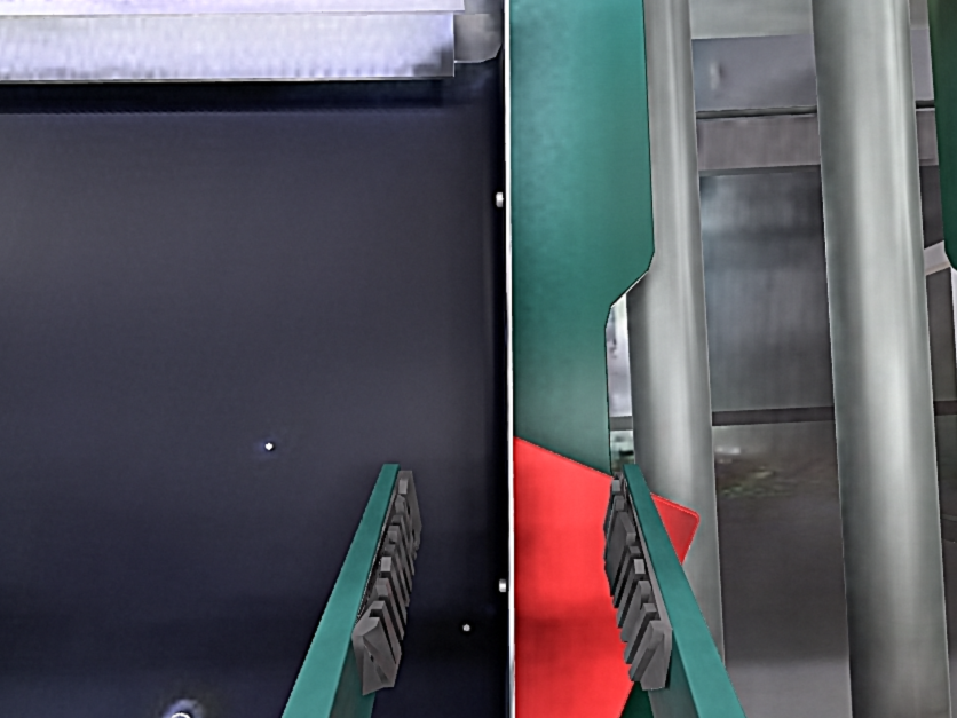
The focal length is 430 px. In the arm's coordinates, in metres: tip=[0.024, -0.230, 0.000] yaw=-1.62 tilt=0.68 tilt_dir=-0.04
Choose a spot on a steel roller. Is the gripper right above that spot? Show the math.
Steel roller: pixel (874, 102)
Where the gripper would land: (510, 492)
Offset right in the picture ≈ 0.181 m
Offset up in the picture ≈ 0.181 m
Picture right, in the arm's axes = (cos(yaw), sin(yaw)) = (cos(-1.62), sin(-1.62)) = (-0.049, -0.999)
Picture up, in the arm's axes = (-sin(yaw), cos(yaw)) = (0.999, -0.049)
Move = offset right * picture right + offset up * picture up = 0.181 * (-0.049, -0.999) + 0.181 * (0.999, -0.049) = (0.172, -0.190) m
Target = tip + move = (0.024, -0.230) + (0.172, -0.190) = (0.196, -0.420) m
Length of the move = sqrt(0.172^2 + (-0.190)^2) = 0.256 m
Lined up (within 0.02 m)? 0.256 >= 0.02, so no
